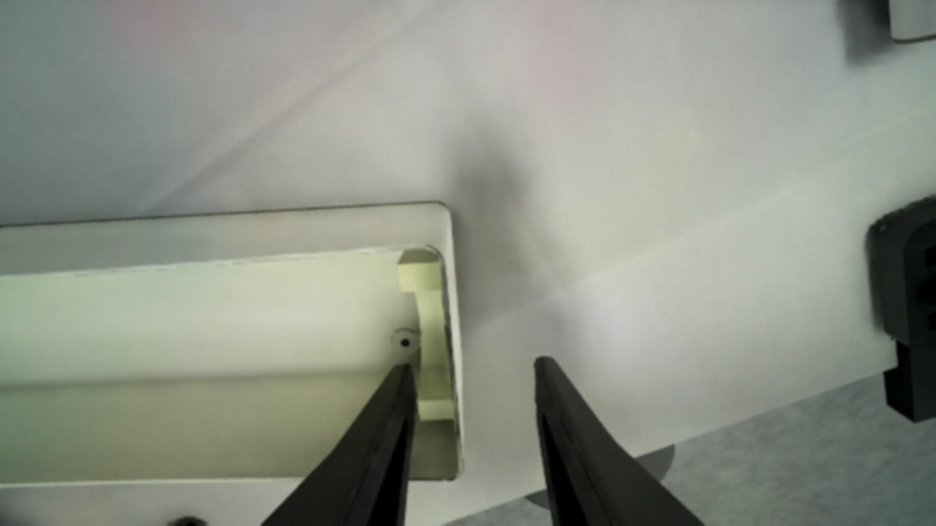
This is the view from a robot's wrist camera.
Please estimate how far the point at (275, 303) lies ahead of the gripper tips along its pointing axis. Use cm. -> 5.3cm.
Along the direction of approach, how far does the point at (129, 434) lie ahead of the tips? Use cm. -> 0.7cm.
Which side would I find the point at (930, 411) on relative to my fingers, left or right? -> Right.
Report the distance the point at (930, 411) lies ahead of the fingertips along the gripper's heading. Use cm. -> 3.4cm.
On which side, left or right, of the fingers is the point at (275, 303)? -> Left.
How should I move, left or right, to get my gripper in line with the point at (129, 434)? -> Left.
